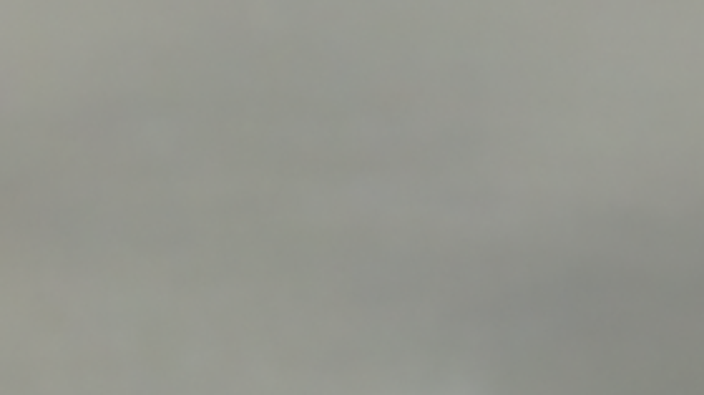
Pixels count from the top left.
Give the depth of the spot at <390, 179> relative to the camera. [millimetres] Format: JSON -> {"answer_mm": 194}
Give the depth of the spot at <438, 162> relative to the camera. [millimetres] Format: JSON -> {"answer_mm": 194}
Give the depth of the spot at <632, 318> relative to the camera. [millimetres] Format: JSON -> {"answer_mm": 191}
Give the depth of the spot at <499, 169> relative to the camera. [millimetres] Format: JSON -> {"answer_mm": 194}
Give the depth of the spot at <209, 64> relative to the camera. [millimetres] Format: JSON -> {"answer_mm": 196}
